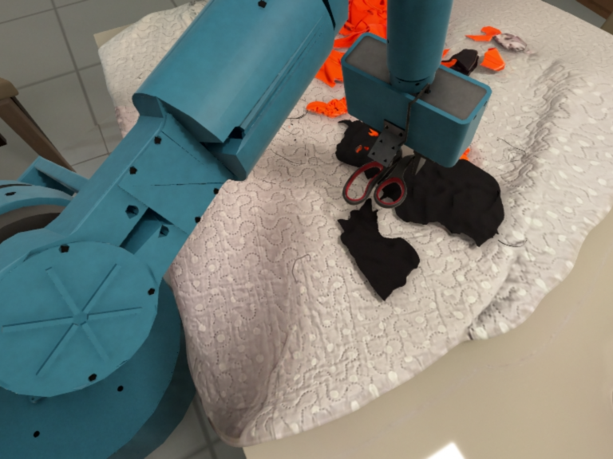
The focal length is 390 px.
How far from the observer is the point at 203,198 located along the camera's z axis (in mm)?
197

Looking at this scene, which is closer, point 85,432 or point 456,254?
point 456,254

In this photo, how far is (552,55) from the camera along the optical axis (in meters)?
0.66

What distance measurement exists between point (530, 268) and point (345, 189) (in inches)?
9.79

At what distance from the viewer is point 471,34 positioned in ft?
2.28

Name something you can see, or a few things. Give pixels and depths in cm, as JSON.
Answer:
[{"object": "joined orange rosettes", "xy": [334, 105], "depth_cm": 65.1}]

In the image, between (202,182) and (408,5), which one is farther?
(408,5)

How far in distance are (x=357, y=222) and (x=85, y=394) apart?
30.40 inches

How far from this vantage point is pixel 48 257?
153mm

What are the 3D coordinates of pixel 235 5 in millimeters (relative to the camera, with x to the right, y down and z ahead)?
(-33, -105, 181)

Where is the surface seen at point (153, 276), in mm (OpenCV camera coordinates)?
(-76, 24, 190)

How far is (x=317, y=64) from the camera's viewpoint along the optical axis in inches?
8.28

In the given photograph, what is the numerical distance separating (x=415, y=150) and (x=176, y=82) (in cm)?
31.4

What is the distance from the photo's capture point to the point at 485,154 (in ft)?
1.90

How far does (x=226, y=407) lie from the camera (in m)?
0.43

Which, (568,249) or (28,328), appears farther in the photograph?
(568,249)

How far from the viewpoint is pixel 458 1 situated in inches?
32.04

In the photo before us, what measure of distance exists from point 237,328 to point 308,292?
10.0cm
